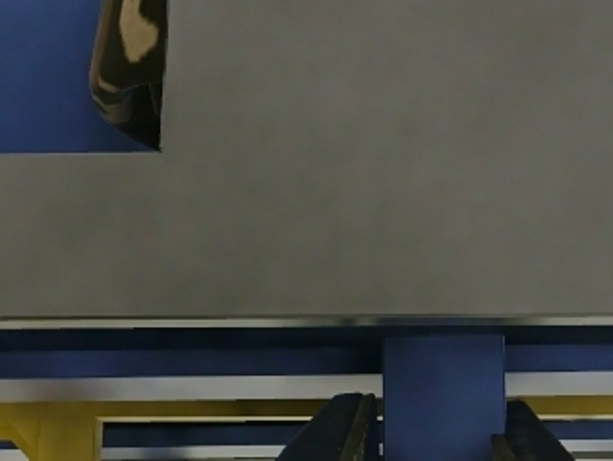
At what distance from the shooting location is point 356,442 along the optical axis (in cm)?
12.8

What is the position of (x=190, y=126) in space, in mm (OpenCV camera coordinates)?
(-10, -9, 115)

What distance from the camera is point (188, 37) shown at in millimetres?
117

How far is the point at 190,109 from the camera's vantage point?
0.377 feet

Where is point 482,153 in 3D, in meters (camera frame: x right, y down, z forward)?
(0.014, -0.006, 0.111)

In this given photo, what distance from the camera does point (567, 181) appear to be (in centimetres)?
11.0

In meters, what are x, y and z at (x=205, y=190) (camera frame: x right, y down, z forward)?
(-0.008, -0.003, 0.113)

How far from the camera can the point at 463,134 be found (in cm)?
11.2

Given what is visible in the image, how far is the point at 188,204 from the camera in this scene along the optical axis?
0.113 metres

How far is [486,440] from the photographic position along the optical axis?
13.2 cm

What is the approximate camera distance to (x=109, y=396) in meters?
0.167

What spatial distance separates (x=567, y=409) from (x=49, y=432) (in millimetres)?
65

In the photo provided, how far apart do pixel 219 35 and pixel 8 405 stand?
0.259 feet

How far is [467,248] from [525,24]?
0.020 metres

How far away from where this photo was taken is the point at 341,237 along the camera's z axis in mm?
111

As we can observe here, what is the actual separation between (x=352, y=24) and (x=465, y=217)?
0.76 inches

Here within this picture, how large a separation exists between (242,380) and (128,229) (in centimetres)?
4.4
